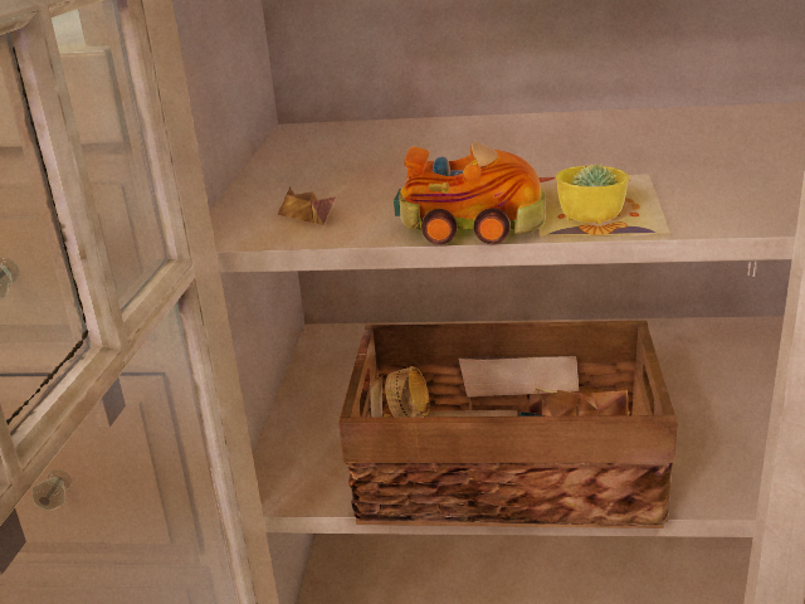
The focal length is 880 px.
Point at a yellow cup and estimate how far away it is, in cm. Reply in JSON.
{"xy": [593, 199], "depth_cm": 71.7}
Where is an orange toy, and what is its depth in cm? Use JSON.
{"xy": [498, 195], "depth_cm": 70.4}
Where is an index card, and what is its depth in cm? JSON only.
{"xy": [556, 370], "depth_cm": 93.1}
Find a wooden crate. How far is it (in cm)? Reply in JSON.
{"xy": [522, 461], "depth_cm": 78.8}
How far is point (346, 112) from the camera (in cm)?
108.6
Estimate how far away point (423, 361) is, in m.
0.95
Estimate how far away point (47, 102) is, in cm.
46.7
